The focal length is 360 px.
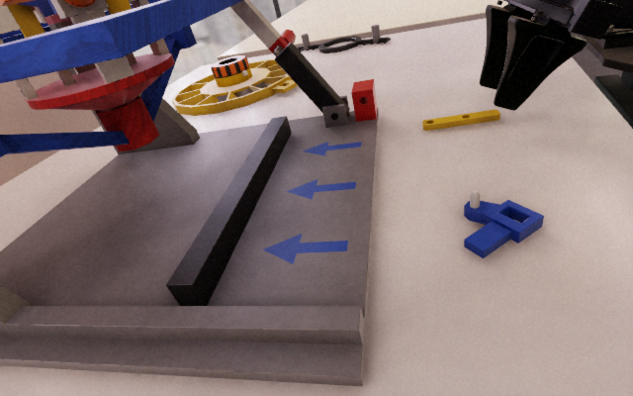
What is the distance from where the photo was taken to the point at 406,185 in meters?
0.286

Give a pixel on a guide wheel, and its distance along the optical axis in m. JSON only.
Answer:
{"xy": [234, 67], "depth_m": 0.588}

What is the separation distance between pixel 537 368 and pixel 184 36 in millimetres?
371

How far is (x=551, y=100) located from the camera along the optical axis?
0.348 meters

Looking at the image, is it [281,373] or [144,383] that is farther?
[144,383]

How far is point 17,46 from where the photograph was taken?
0.425 feet

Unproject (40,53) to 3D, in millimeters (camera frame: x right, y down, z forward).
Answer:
(-101, -53, 130)

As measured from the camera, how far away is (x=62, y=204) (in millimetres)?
379

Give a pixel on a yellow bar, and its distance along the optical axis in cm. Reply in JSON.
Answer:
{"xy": [431, 123], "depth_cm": 35.6}

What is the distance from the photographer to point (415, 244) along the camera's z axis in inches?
9.10

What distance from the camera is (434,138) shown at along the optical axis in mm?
338

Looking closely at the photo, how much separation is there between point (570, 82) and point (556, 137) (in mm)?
122

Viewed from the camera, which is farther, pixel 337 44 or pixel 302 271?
pixel 337 44

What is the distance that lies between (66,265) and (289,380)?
21.9 cm

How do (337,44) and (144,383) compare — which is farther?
(337,44)

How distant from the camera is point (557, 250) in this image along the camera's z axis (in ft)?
0.665

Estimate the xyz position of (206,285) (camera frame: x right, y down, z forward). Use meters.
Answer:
(-0.067, 0.053, 0.216)

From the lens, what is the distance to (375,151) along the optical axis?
32.4 centimetres

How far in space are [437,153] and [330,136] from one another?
112 mm
